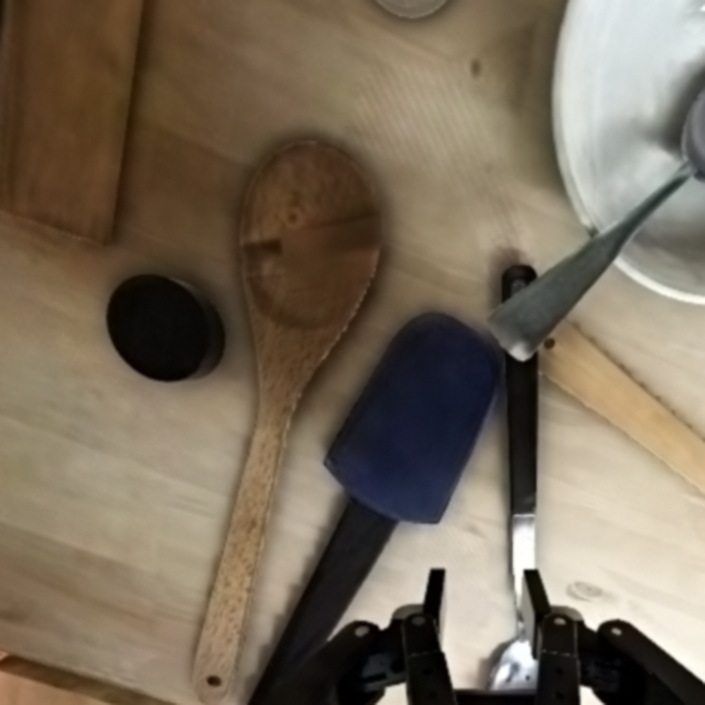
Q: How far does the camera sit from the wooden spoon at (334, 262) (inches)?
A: 9.2in
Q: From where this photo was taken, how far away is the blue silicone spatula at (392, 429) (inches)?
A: 8.6in
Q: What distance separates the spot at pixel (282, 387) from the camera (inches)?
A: 9.3in
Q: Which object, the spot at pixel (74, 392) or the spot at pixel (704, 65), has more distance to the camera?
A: the spot at pixel (74, 392)
